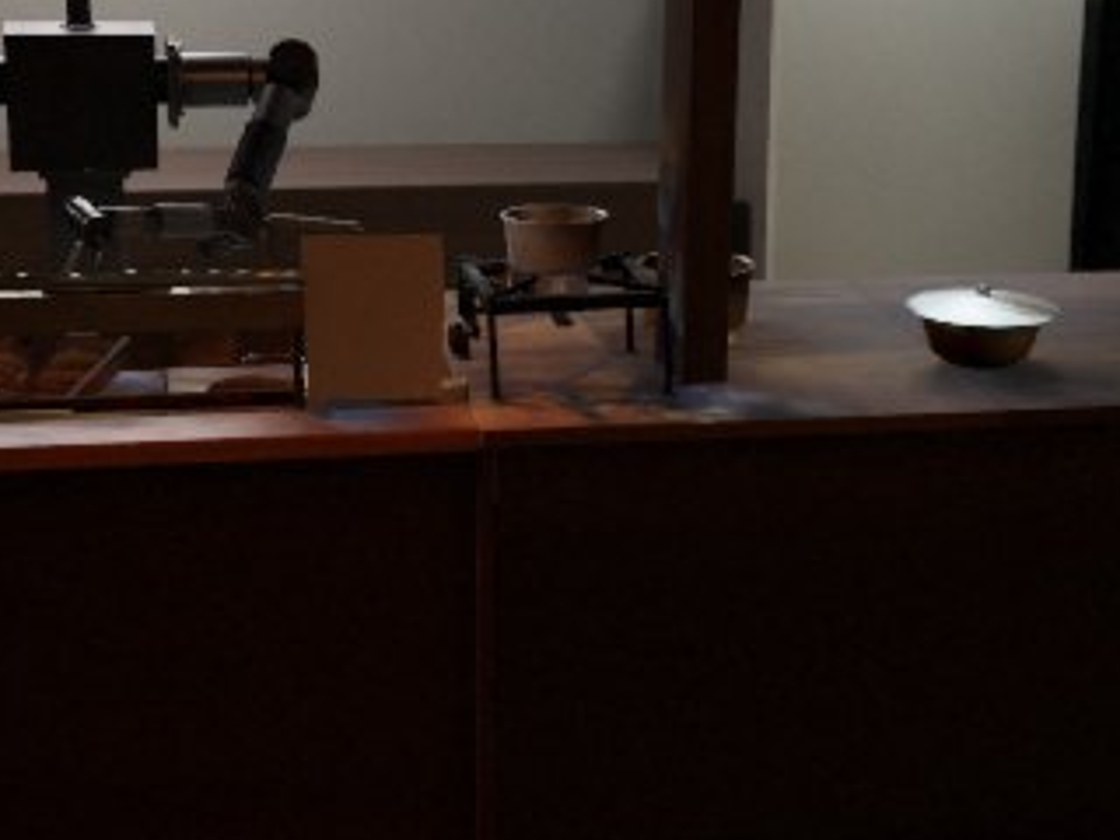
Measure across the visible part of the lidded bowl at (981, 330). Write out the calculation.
Real span ~ 15.7 cm
Edges: (983, 284), (983, 370)
Apparent span = 370 - 284 = 86 px
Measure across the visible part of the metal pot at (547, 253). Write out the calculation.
Real span ~ 15.3 cm
Edges: (508, 239), (601, 239)
Apparent span = 601 - 508 = 93 px
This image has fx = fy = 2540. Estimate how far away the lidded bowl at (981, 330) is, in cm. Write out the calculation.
Distance from the camera = focal length * real span / apparent span = 2540 * 15.7 / 86 = 463.7 cm
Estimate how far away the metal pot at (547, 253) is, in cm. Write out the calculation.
Distance from the camera = focal length * real span / apparent span = 2540 * 15.3 / 93 = 417.9 cm
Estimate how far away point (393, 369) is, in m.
4.07
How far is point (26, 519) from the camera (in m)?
3.91
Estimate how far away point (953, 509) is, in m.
4.22
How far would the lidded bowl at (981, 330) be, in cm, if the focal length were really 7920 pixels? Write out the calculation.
Distance from the camera = focal length * real span / apparent span = 7920 * 15.7 / 86 = 1445.9 cm
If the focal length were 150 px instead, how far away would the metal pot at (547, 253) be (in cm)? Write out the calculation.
Distance from the camera = focal length * real span / apparent span = 150 * 15.3 / 93 = 24.7 cm
